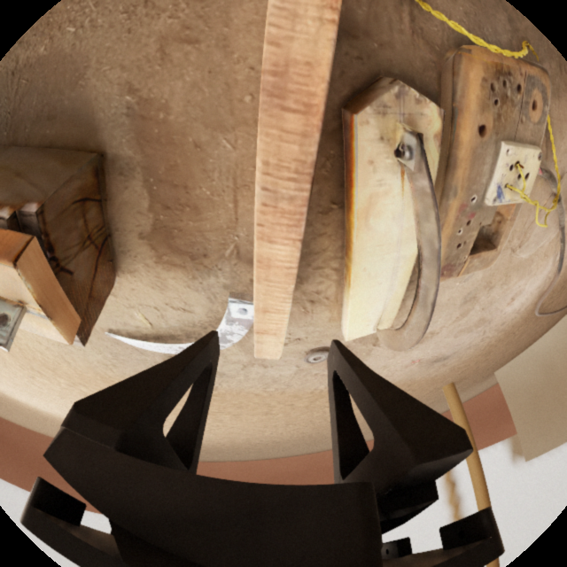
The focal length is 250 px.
how far away is the point at (180, 439) from the camera in this shot
Tell me briefly.
Answer: It's roughly 8.0 centimeters from the lens.
How far away from the viewer does the yellowish board seen at (384, 130) sit? Tell me briefly.
Answer: Close to 15.0 centimeters.
Can you measure the yellowish board seen at (384, 130) to the point at (449, 110)? Tell me briefly.
Answer: Roughly 7.0 centimeters.
Measure the straight-line distance from the point at (474, 181) to the reddish board seen at (305, 63). Tell me briefly.
Answer: Estimated: 19.5 centimeters.
I'd like to know the distance between the point at (366, 91) and the point at (371, 83). Tell me briefly.
Answer: 1.2 centimeters
